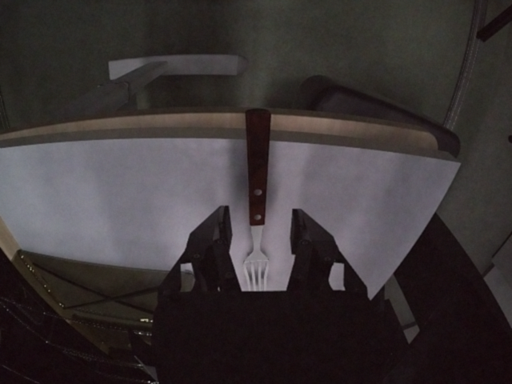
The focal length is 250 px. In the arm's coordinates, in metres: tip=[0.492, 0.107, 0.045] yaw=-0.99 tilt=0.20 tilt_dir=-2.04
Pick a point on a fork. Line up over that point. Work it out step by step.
Fork: at (261, 120)
Where the gripper would land: (258, 205)
Error right in the image ≈ 0.001 m
Error up in the image ≈ 0.070 m
Image right, in the arm's axes = (cos(yaw), sin(yaw)) = (cos(-0.99), sin(-0.99)) = (0.549, -0.836)
Image up, in the arm's axes = (-sin(yaw), cos(yaw)) = (0.836, 0.549)
Move = error right × image right + error up × image up = 0.001 × (0.549, -0.836) + 0.070 × (0.836, 0.549) = (0.059, 0.038) m
Target = tip + move = (0.492, 0.107) + (0.059, 0.038) = (0.551, 0.145) m
Distance to move = √(0.059² + 0.038²) = 0.070 m
Lined up already (within 0.02 m)? 0.070 ≥ 0.02, so no
